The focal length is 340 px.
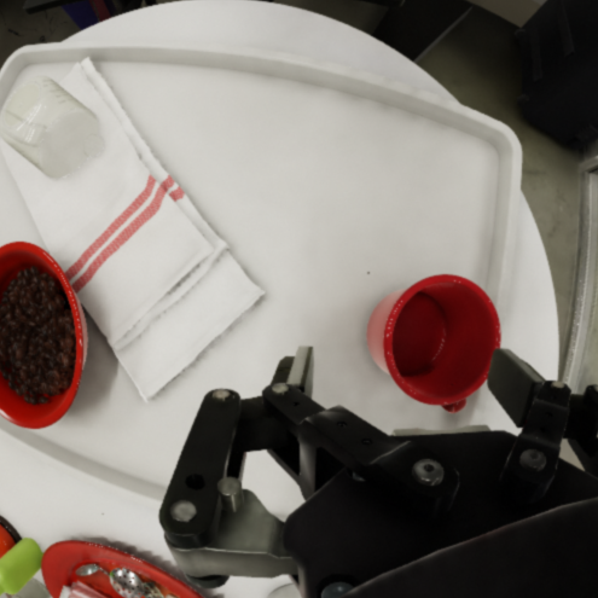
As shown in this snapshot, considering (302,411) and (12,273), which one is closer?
(302,411)

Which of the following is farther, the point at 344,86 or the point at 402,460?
the point at 344,86

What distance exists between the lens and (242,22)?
11.86 inches

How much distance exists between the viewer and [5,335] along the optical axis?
0.255 metres

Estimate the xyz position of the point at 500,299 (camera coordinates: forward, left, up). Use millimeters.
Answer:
(277, -184, -1)

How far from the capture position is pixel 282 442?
0.107 metres

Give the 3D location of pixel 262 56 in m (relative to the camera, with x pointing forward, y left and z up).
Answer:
(0.271, 0.040, 0.230)

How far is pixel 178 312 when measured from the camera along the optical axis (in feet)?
0.943

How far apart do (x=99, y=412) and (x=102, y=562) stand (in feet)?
0.686

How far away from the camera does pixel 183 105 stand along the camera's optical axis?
0.963ft

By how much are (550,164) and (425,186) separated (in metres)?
1.287

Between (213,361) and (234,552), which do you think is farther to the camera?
(213,361)

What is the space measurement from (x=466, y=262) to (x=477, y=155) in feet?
0.392

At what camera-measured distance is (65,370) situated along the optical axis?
0.260 metres

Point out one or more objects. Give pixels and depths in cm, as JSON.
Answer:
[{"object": "red bowl", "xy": [25, 401], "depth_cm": 24.8}, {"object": "red mug", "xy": [443, 366], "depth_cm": 27.6}]

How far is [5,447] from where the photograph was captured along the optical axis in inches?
11.17

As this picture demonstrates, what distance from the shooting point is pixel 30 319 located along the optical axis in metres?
0.262

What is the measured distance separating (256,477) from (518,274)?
0.333 meters
